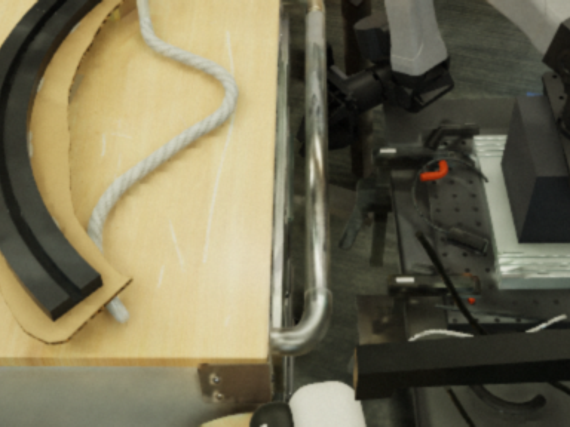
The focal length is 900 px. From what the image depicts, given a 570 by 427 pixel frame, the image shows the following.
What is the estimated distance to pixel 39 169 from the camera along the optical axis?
3.380 ft

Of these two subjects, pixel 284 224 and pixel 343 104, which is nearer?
pixel 284 224

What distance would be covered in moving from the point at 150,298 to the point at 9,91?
34.5 cm

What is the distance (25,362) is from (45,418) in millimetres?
126

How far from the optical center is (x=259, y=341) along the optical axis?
0.935m

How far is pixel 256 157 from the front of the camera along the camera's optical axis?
43.75 inches

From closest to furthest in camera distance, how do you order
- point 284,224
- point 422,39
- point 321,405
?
point 321,405 → point 284,224 → point 422,39

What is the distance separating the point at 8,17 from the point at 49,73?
22.4 centimetres

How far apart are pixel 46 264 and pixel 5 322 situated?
0.088 m

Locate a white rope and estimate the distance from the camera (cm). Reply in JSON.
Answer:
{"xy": [119, 190], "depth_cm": 105.9}

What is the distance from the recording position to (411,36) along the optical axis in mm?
1208

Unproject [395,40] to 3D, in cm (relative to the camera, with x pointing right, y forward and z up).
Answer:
(15.2, 123.7, 23.7)

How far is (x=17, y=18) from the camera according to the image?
130.9 centimetres

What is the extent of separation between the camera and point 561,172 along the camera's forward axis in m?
1.049

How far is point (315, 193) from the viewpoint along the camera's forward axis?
3.577ft

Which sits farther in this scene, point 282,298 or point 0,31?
point 0,31

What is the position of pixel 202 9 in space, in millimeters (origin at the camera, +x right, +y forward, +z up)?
(-120, 1313, 298)

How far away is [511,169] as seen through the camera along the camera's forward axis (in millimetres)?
1170
